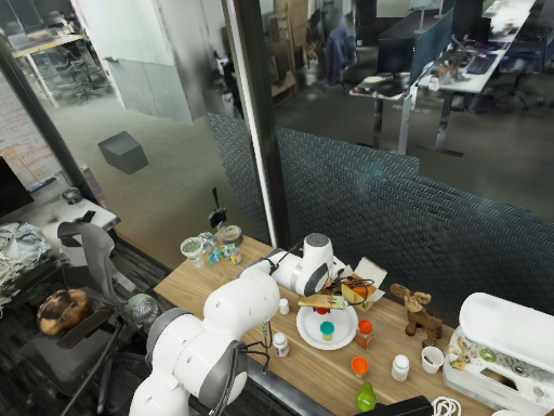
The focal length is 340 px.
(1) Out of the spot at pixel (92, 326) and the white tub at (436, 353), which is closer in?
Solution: The white tub at (436, 353) sits closer.
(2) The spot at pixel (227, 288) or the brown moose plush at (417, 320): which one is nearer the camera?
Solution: The spot at pixel (227, 288).
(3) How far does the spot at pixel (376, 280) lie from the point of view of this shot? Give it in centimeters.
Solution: The depth is 122.9 cm.
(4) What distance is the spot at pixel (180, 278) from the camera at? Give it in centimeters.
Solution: Its depth is about 147.3 cm.
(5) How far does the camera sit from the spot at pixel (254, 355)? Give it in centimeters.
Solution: Around 116.3 cm.
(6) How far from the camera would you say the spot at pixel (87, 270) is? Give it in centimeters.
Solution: Close to 199.4 cm.
